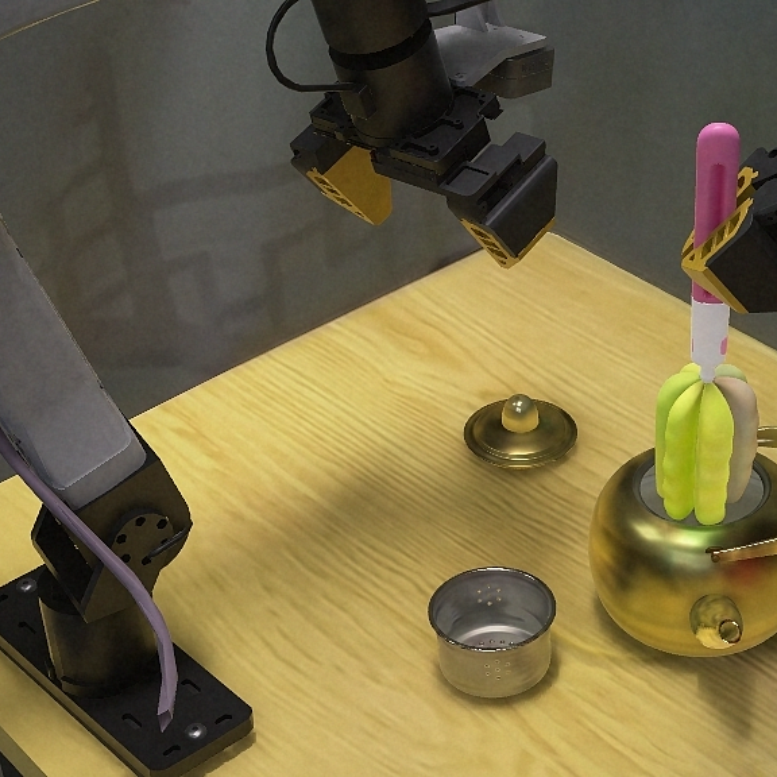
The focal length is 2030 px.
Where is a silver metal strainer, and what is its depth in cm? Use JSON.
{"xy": [460, 661], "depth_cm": 114.6}
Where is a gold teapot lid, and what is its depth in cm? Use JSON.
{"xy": [524, 440], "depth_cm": 134.6}
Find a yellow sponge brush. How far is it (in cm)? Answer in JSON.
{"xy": [714, 439], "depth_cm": 106.7}
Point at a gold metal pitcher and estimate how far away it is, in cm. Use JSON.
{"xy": [737, 576], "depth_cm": 113.4}
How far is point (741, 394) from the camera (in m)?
1.07
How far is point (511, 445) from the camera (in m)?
1.34
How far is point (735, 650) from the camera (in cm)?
117.0
